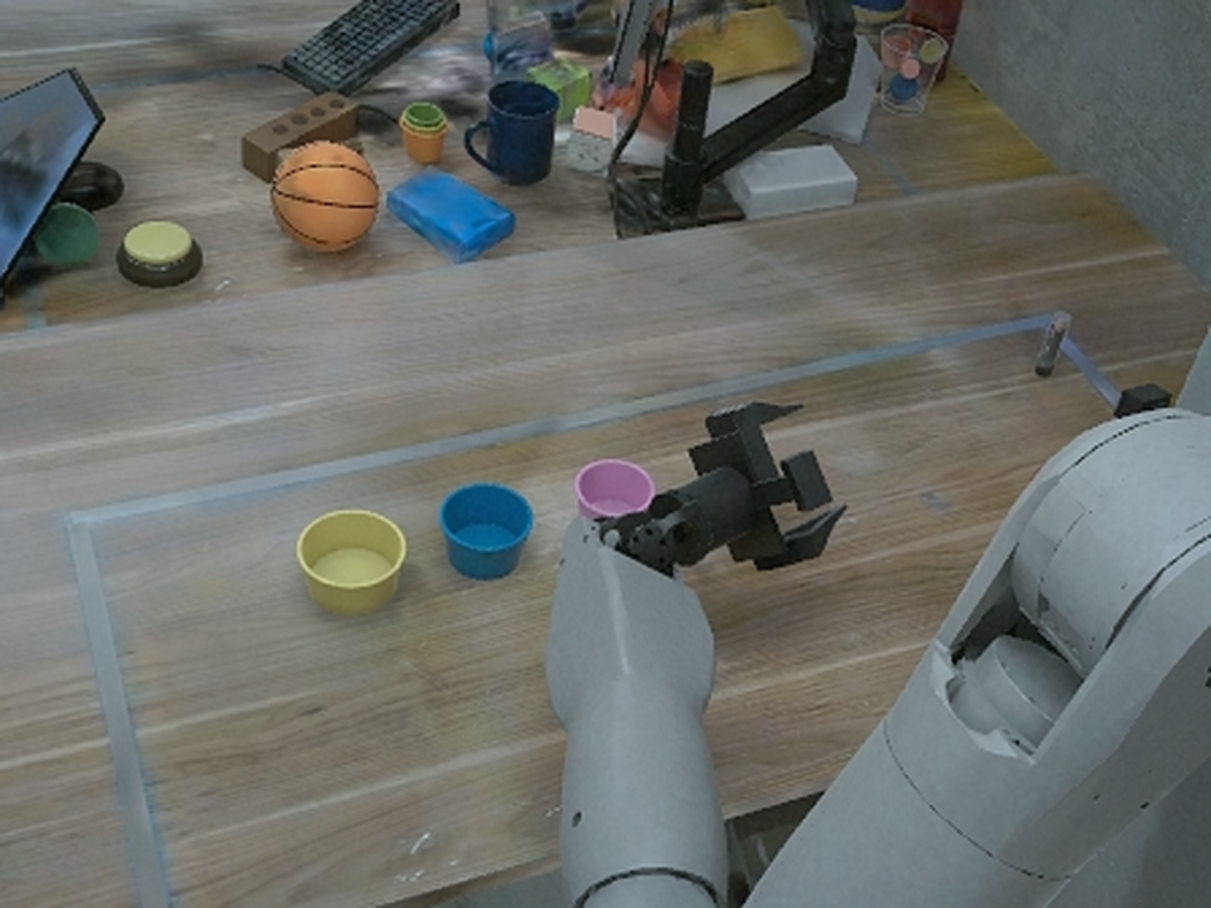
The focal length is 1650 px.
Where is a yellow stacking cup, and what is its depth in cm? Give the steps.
Pixel: (366, 558)
Edges: (300, 563), (402, 563)
Span in pixels = 402 - 300 = 102 px
Real span: about 8.6 cm
Depth = focal length * real span / span in pixels = 1650 * 8.6 / 102 = 139.1 cm
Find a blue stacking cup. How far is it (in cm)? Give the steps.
Pixel: (477, 512)
Edges: (485, 484), (485, 581)
Span in pixels = 581 - 484 = 97 px
Real span: about 8.9 cm
Depth = focal length * real span / span in pixels = 1650 * 8.9 / 97 = 151.4 cm
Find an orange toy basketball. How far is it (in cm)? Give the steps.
Pixel: (317, 198)
Edges: (324, 140), (324, 251)
Span in pixels = 251 - 140 = 111 px
Real span: about 11.8 cm
Depth = focal length * real span / span in pixels = 1650 * 11.8 / 111 = 175.4 cm
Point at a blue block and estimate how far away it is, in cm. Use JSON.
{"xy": [458, 231], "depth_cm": 184.0}
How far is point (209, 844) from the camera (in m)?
1.225
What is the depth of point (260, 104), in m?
2.022
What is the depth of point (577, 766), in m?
1.061
